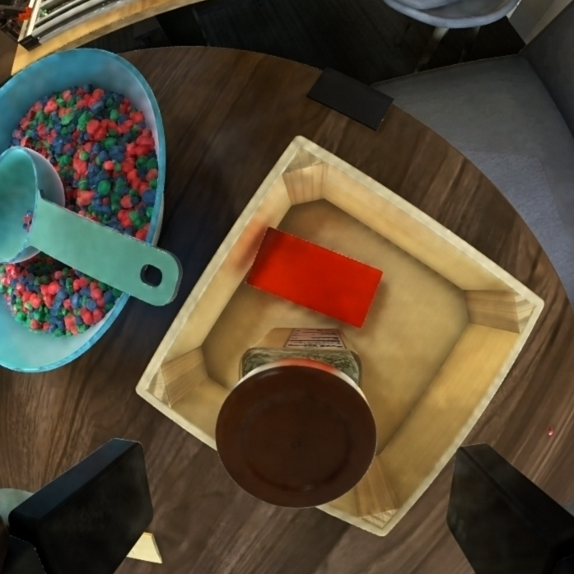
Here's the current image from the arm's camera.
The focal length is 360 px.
Q: How far away does the spot at pixel (x=463, y=11) sit from the point where this was shot?
A: 79.2cm
Q: How far away does the spot at pixel (x=154, y=501) sit from the point where this was shot?
A: 20.6cm
Q: How far away does the teal measuring scoop located at (x=24, y=204) sit from the point where this was shot?
A: 17.4cm
Q: How far away does the spot at pixel (x=220, y=18) sit from the point where this was shot?
A: 130.2cm
Q: How far away does the spot at pixel (x=250, y=26) sit from the point where this was shot?
A: 128.7cm
Q: How far away does the spot at pixel (x=119, y=364) sit from the point where this was shot?
A: 20.8cm
Q: Pick the farther one: the spot at pixel (x=277, y=386) or the spot at pixel (x=119, y=46).
A: the spot at pixel (x=119, y=46)
